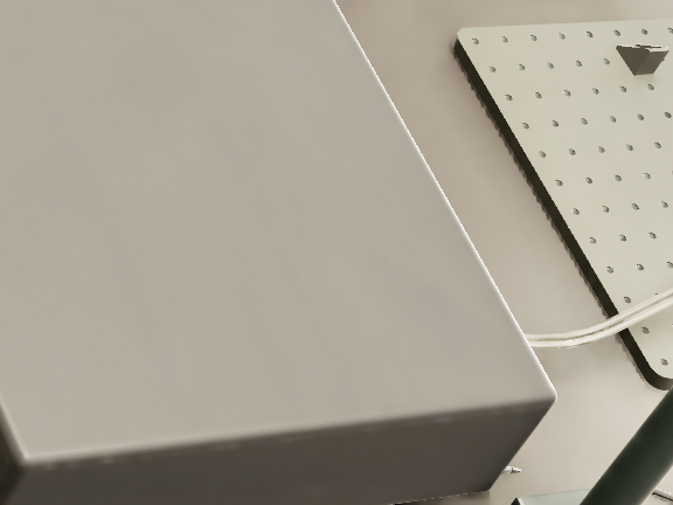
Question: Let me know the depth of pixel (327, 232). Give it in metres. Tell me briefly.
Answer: Roughly 1.68 m from the viewpoint.

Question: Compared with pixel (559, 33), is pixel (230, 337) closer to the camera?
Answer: Yes

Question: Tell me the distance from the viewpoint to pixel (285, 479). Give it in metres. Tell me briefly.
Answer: Roughly 1.61 m from the viewpoint.

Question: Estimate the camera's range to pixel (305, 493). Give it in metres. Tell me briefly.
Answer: 1.63 m.

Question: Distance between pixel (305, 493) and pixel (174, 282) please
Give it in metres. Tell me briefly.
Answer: Somewhere around 0.14 m.

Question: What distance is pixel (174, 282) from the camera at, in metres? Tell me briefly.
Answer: I'd estimate 1.60 m.

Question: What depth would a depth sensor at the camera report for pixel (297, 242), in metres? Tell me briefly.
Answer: It's about 1.67 m away.

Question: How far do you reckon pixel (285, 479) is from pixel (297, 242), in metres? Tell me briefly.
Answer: 0.14 m

